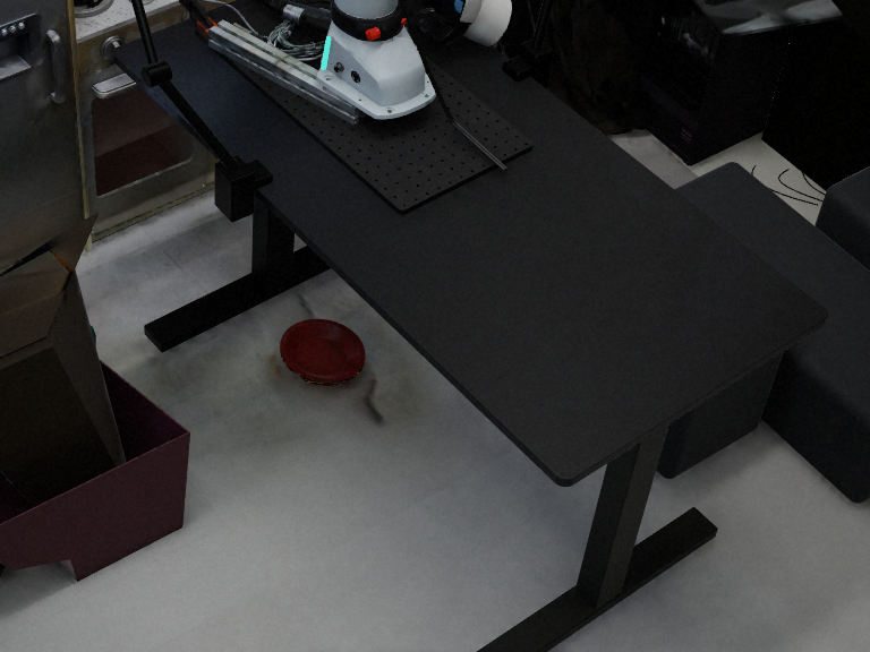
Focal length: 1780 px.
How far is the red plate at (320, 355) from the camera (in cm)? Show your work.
Actual size: about 17.4 cm
Opposite edges: (280, 350), (364, 350)
Apparent size = 364 - 280 = 84 px
Distance = focal length * actual size / apparent size = 1780 * 17.4 / 84 = 368.7 cm
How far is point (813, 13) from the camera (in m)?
3.93
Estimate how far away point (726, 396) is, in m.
3.44
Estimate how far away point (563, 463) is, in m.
2.64
